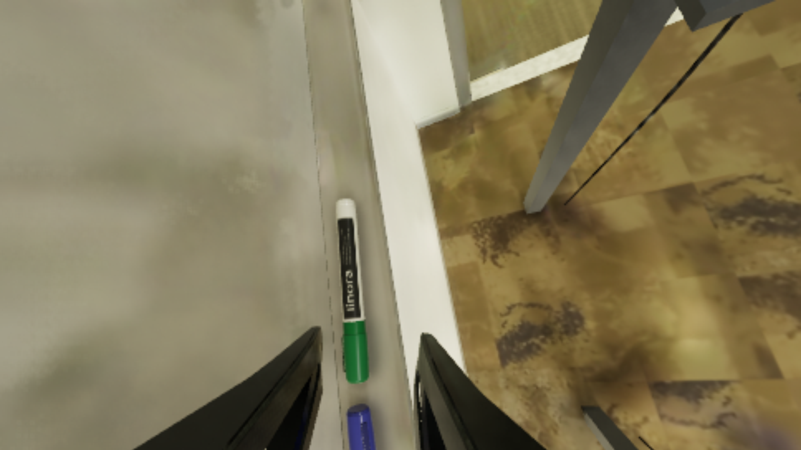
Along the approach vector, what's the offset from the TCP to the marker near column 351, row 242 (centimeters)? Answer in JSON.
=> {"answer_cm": 10.7}
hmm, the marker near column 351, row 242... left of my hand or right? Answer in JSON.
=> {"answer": "left"}
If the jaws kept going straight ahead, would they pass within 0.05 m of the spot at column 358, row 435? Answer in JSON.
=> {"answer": false}
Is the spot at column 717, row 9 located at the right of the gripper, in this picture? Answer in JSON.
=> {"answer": true}
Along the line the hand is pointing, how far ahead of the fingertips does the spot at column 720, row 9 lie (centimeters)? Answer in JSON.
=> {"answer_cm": 11.6}
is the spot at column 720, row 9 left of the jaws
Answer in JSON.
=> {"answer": false}
